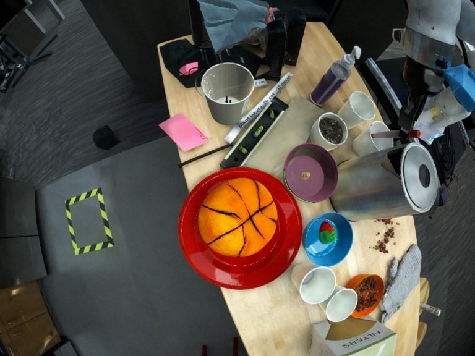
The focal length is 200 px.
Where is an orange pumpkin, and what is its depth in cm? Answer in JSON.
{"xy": [227, 218], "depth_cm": 31.2}
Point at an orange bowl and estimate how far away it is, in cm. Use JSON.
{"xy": [352, 282], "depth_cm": 39.0}
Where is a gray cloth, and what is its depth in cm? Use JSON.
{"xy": [403, 279], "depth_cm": 39.9}
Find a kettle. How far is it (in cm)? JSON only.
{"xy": [365, 196], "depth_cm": 31.6}
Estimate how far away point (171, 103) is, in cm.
45.6
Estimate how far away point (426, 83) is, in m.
0.189
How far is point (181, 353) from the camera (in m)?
1.183
